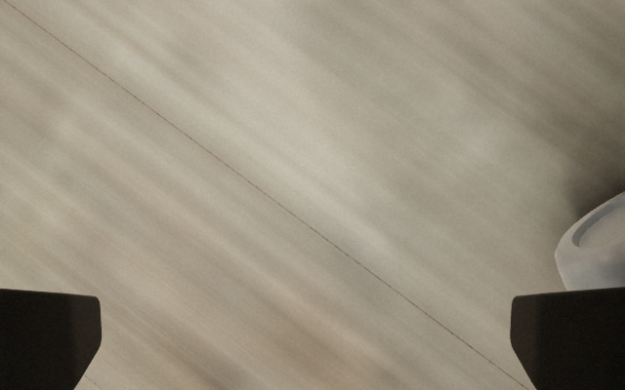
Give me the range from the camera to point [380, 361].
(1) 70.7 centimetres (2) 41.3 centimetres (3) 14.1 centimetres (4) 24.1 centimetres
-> 4
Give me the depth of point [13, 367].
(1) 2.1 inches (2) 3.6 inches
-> 2
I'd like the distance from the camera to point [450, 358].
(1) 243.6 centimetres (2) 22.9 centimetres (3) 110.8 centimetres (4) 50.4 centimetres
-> 2
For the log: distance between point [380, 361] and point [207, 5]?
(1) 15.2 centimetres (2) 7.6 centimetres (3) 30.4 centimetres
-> 1
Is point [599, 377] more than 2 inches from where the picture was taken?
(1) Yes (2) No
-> 1
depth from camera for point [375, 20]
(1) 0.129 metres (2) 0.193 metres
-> 2
